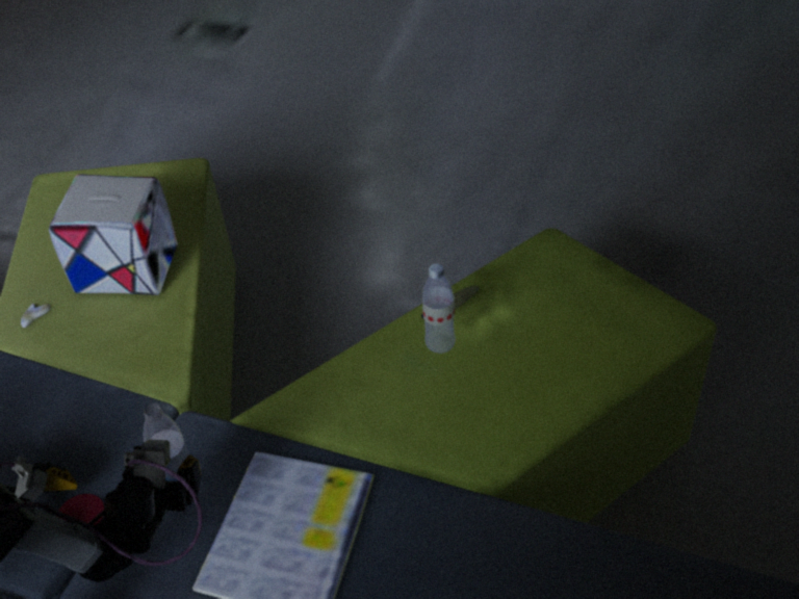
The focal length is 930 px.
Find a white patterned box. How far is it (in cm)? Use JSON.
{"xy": [109, 215], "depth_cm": 205.5}
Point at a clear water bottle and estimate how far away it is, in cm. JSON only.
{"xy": [440, 296], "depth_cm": 186.8}
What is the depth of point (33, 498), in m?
1.657
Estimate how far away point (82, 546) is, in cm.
140.0
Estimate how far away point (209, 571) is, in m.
1.638
